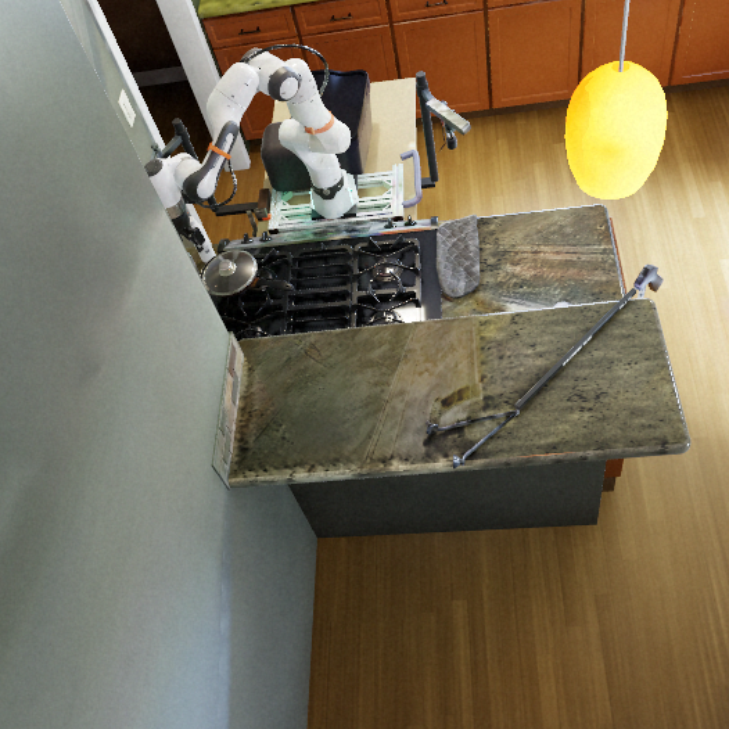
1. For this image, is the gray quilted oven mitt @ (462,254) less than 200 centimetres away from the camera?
no
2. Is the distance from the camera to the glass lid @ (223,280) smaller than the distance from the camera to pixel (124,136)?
no
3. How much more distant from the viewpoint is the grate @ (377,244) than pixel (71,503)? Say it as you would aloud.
one hundred forty-one centimetres
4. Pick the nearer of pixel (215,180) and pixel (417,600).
pixel (215,180)
